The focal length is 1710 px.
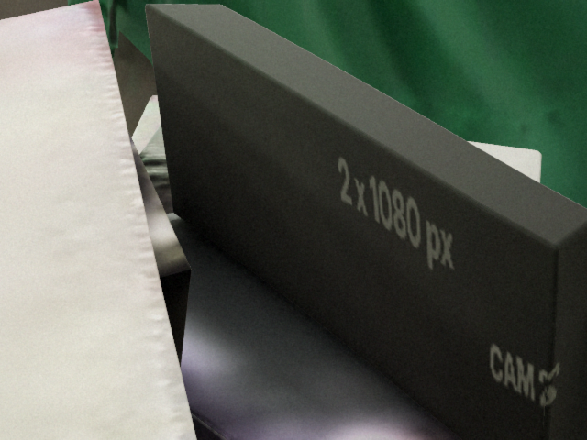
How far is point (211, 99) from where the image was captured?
53.7 cm

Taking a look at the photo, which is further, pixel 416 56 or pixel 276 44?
pixel 416 56

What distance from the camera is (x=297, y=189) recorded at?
0.50m

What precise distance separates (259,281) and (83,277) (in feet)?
0.41

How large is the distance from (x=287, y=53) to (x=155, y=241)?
0.09 m

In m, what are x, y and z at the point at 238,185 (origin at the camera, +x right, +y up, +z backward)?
(-0.017, 0.011, -0.540)

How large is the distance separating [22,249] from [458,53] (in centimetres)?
100.9

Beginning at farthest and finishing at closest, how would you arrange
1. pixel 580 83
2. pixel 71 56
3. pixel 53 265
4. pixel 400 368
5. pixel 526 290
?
1. pixel 580 83
2. pixel 71 56
3. pixel 400 368
4. pixel 53 265
5. pixel 526 290

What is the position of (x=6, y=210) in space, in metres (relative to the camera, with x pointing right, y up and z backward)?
(-0.080, 0.003, -0.474)

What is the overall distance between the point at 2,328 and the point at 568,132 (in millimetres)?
931

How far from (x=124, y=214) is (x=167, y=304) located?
0.03 m

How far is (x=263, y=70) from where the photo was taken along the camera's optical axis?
0.50 m

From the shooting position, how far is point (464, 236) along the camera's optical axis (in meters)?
0.42

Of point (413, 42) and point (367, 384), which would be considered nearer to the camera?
point (367, 384)

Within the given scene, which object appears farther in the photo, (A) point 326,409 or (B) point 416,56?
(B) point 416,56

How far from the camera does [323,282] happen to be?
1.650 feet

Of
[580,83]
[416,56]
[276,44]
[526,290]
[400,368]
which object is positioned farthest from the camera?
[416,56]

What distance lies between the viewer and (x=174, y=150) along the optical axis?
1.904 feet

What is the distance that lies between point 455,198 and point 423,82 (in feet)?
3.47

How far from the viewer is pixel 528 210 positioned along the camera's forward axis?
41.2 centimetres

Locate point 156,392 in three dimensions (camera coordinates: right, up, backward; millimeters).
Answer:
(-31, -39, -383)

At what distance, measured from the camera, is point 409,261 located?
44.8 cm

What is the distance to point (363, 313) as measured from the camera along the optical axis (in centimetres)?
48.2
